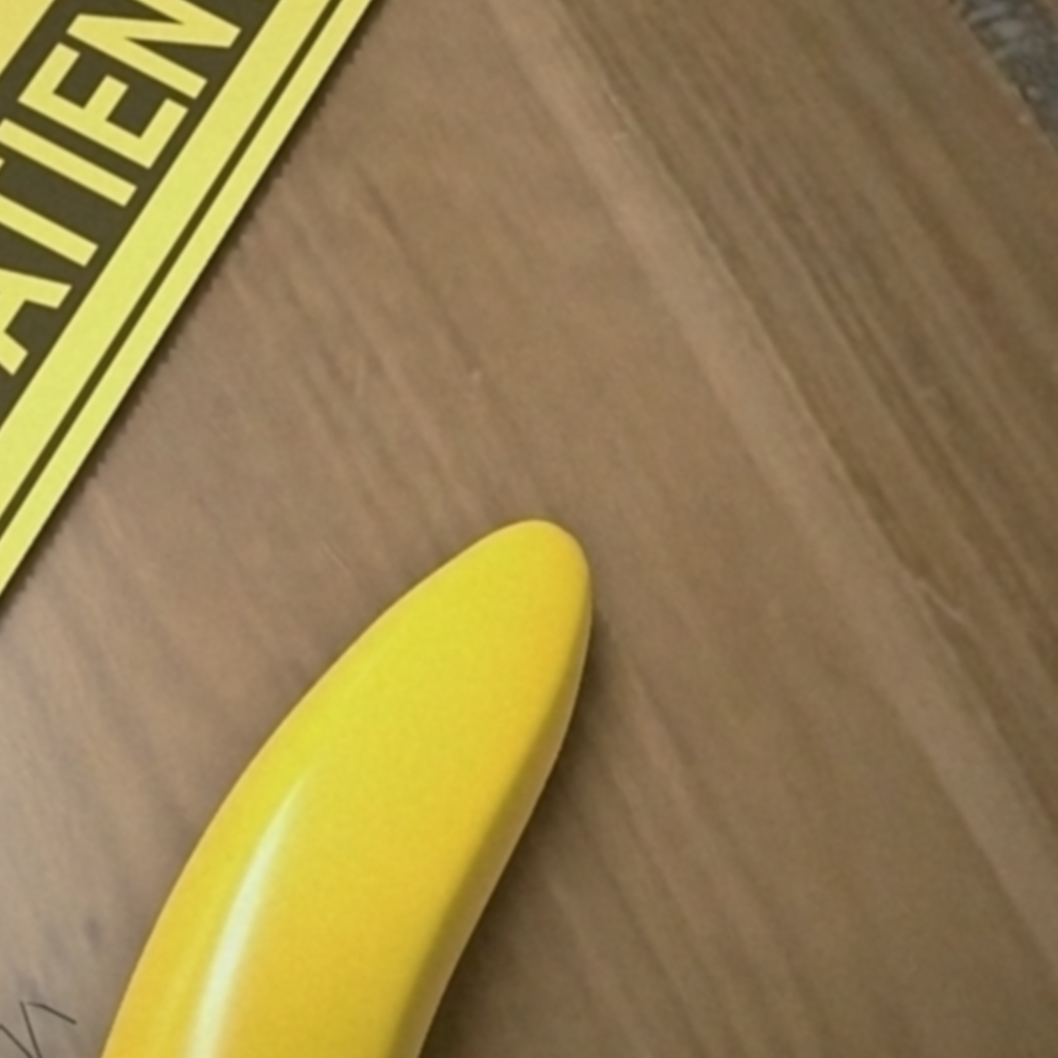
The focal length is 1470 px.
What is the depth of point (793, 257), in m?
0.235
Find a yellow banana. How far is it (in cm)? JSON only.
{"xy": [218, 1005], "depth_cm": 15.6}
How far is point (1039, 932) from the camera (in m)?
0.205
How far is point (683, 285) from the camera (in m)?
0.231
